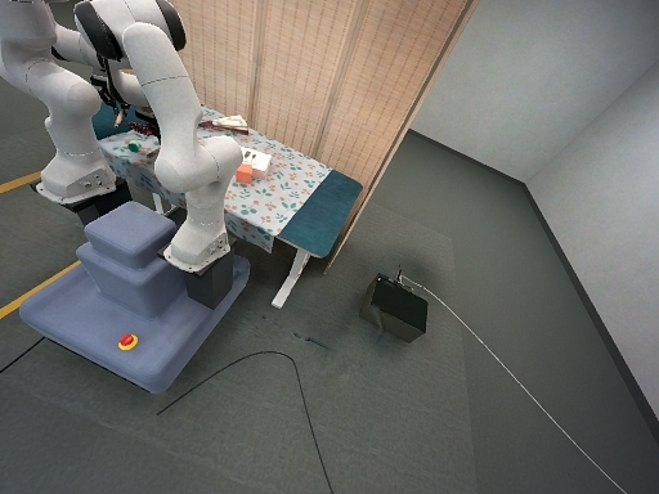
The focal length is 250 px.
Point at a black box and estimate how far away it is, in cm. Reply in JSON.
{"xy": [391, 313], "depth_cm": 168.2}
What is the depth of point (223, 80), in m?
1.568
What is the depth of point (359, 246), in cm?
231.6
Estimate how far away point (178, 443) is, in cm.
112.0
